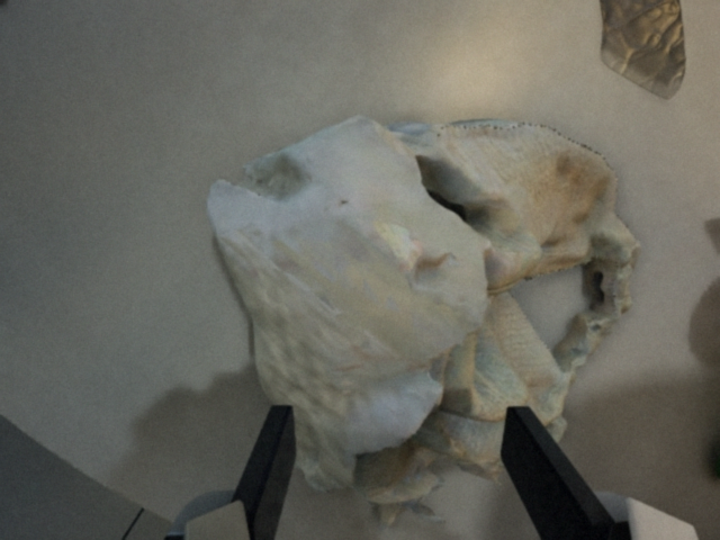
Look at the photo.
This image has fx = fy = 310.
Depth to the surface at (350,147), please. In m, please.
approx. 0.106 m
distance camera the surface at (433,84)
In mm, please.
approx. 162 mm
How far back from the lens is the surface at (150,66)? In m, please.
approx. 0.157 m
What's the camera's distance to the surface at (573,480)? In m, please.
approx. 0.076 m
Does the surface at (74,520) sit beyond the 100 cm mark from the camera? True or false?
false
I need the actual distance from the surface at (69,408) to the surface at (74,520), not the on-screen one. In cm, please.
approx. 47.4 cm
